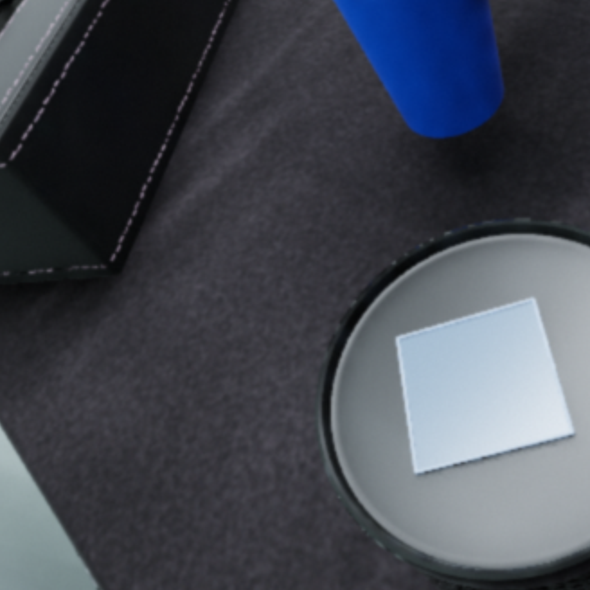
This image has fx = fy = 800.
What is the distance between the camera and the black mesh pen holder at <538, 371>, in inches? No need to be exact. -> Approx. 7 inches
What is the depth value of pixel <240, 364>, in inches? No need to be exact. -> Approx. 13 inches
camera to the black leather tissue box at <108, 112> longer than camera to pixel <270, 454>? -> Yes
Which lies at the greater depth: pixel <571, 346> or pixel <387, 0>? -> Pixel <387, 0>
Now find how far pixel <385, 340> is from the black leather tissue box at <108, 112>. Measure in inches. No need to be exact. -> Approx. 10 inches
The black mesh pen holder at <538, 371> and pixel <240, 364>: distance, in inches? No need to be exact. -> Approx. 7 inches
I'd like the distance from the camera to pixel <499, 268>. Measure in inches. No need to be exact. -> Approx. 8 inches
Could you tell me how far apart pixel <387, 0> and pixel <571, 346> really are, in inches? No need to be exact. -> Approx. 6 inches
